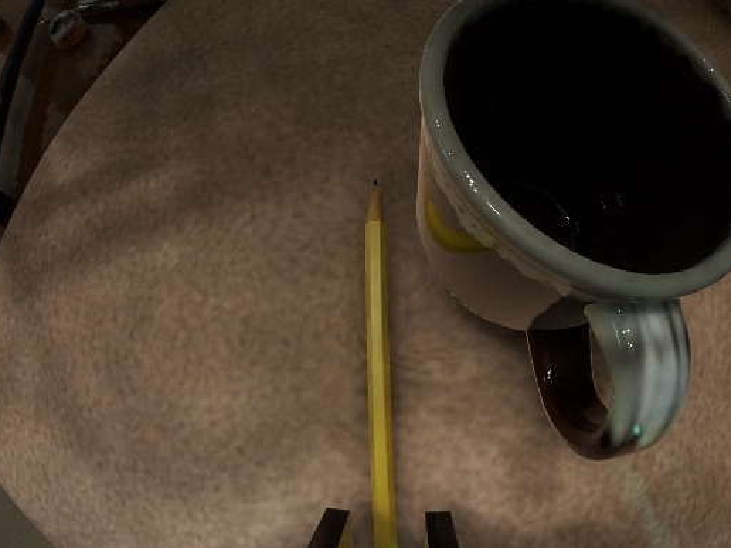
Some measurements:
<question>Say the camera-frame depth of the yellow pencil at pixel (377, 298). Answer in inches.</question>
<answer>Depth: 5.4 inches.</answer>
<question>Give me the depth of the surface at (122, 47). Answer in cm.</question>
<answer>19.3 centimeters from the camera.</answer>
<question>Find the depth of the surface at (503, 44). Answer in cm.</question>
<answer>It's roughly 8.7 centimeters from the lens.</answer>
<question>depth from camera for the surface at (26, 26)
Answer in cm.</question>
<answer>I'd say 18.5 centimeters.</answer>
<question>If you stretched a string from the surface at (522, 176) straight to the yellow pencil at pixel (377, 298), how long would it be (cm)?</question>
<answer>Around 7.0 centimeters, point to point.</answer>
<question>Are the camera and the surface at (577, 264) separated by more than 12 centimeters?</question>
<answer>no</answer>
